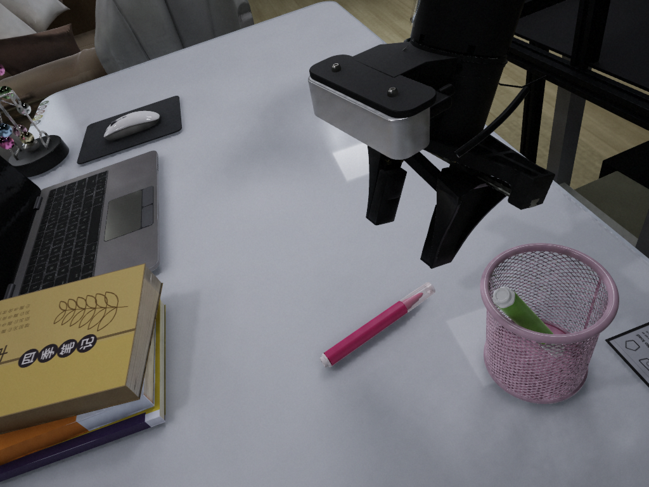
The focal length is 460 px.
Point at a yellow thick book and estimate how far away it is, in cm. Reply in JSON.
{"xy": [83, 333], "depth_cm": 43.9}
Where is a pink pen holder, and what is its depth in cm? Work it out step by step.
Location: (557, 378)
Edges: (504, 390), (570, 248)
Apparent size = √((570 − 504)² + (390 − 248)²) = 157 px
Real size ≈ 12.4 cm
Distance from the camera = focal length × real size ÷ apparent size = 460 × 12.4 ÷ 157 = 36.3 cm
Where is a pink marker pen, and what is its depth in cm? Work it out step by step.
Location: (341, 352)
Edges: (322, 363), (404, 305)
Apparent size = √((404 − 322)² + (363 − 305)²) = 100 px
Real size ≈ 9.5 cm
Distance from the camera = focal length × real size ÷ apparent size = 460 × 9.5 ÷ 100 = 43.7 cm
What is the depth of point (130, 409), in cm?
41.5
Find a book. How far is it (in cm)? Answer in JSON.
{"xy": [150, 415], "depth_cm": 41.6}
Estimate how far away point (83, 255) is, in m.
0.610
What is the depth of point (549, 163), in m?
1.095
